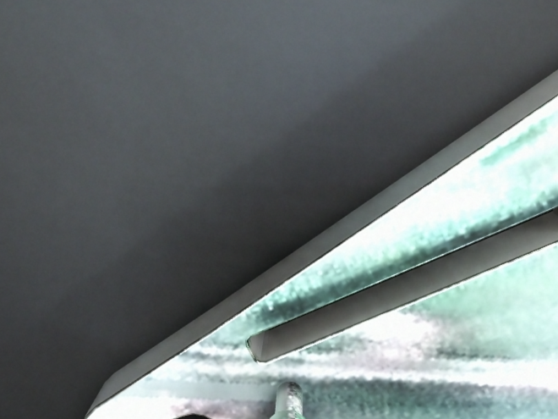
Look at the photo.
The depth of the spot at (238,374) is 7 in.
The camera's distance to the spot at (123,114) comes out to 7 in.
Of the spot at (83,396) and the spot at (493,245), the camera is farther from the spot at (83,396).
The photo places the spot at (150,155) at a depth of 7 in.
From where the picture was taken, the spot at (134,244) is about 7 in away.
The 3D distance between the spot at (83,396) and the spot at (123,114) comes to 4 in.
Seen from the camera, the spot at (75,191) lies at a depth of 7 in.
